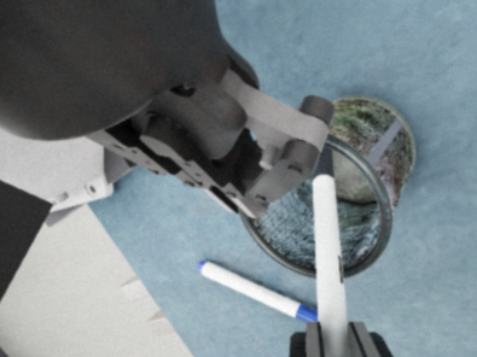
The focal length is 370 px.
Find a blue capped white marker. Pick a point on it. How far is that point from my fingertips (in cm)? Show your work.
Where the fingertips would meet: at (335, 348), depth ≈ 17.0 cm
Blue capped white marker: at (216, 273), depth ≈ 38.9 cm
Forward = object depth - fingertip depth = 38.9 - 17.0 = 21.9 cm
Right of the fingertips ≈ -9.9 cm
Down from the fingertips ≈ -0.1 cm
Distance = √(forward² + right² + down²) = √(21.9² + (-9.9)² + (-0.1)²) = 24.0 cm
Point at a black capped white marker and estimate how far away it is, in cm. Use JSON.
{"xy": [336, 312], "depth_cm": 17.5}
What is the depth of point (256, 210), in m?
0.21
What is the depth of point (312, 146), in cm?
11.8
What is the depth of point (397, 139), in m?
0.23
